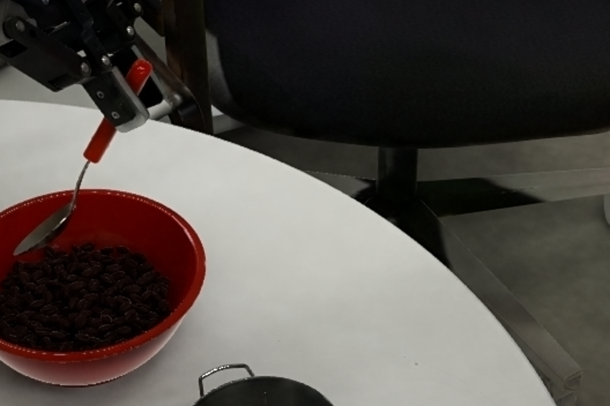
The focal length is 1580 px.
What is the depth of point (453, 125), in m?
1.74
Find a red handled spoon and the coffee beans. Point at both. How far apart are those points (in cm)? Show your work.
Red handled spoon: pixel (35, 242), depth ≈ 98.1 cm
Coffee beans: pixel (61, 265), depth ≈ 105.2 cm
Offset across the image ≈ 2.5 cm
Depth offset = 105.2 - 98.1 = 7.1 cm
Distance = sqrt(offset across the image^2 + depth offset^2) = sqrt(2.5^2 + 7.1^2) = 7.5 cm
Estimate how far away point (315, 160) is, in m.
2.40
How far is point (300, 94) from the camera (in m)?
1.74
